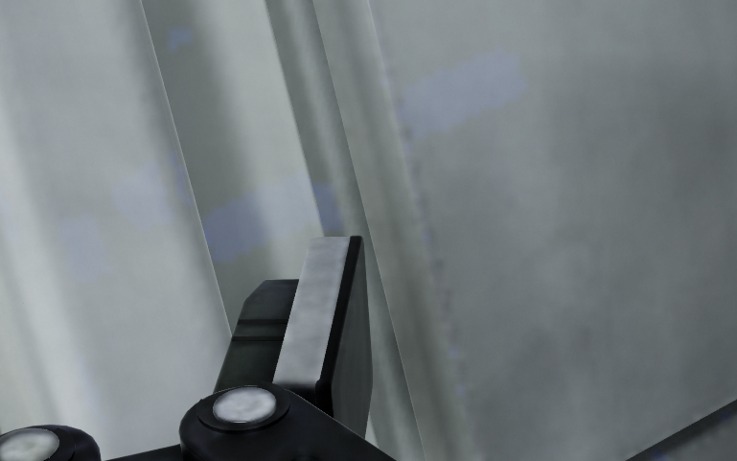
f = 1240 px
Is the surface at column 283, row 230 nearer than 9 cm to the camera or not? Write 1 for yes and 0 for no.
0
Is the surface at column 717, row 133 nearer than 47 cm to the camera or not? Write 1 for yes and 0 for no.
1
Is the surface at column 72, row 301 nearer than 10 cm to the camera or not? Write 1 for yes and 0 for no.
0
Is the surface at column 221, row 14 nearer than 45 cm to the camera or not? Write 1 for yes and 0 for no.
1
